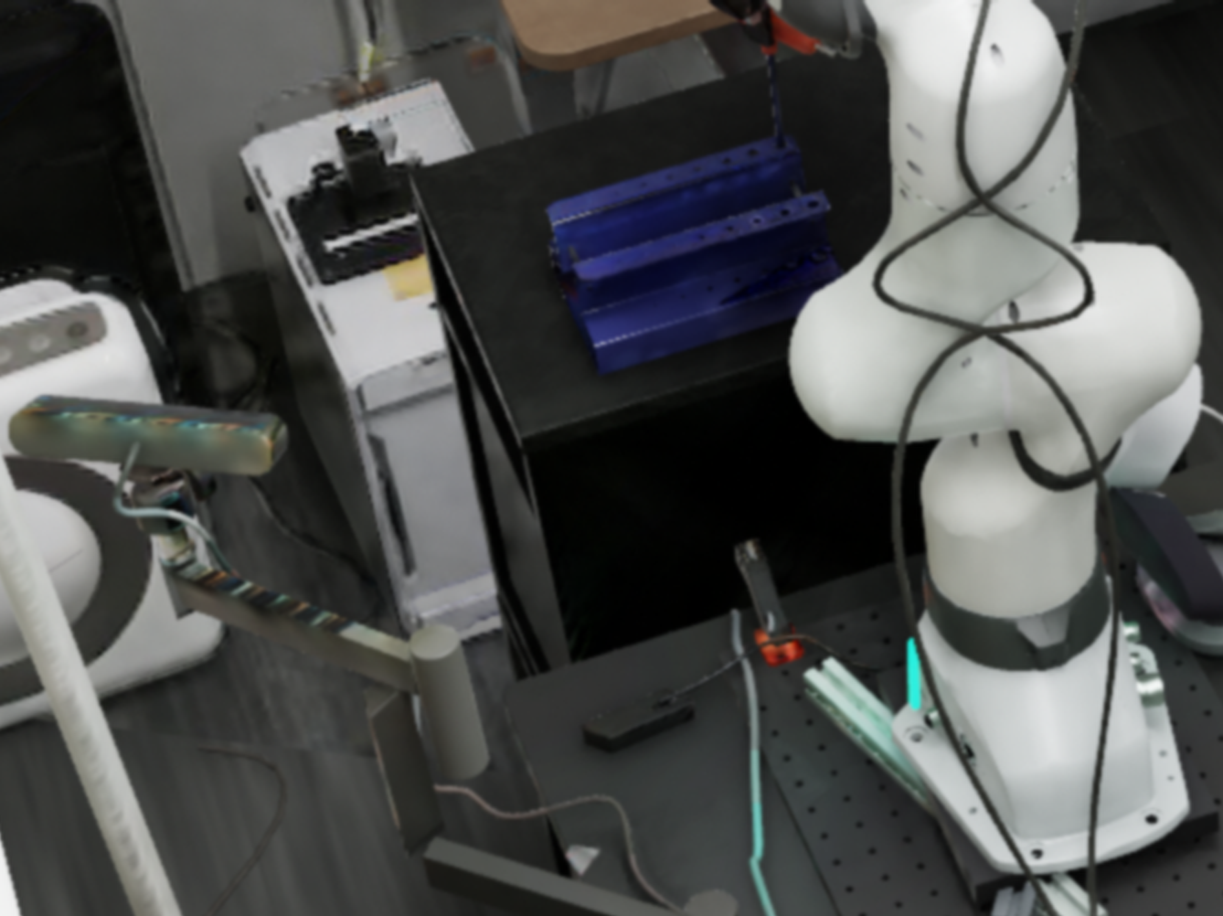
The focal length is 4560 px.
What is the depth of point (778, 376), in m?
3.322
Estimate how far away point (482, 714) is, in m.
4.429
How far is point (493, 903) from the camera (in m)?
2.782
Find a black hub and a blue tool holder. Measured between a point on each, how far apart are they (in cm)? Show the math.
Black hub: pixel (634, 729), depth ~ 317.1 cm
Blue tool holder: pixel (683, 257), depth ~ 331.6 cm
Difference in the image plane ~ 34.0 cm
Depth difference = 331.6 - 317.1 = 14.5 cm
Total distance = sqrt(difference in the image plane**2 + depth difference**2) = sqrt(34.0**2 + 14.5**2) = 37.0 cm
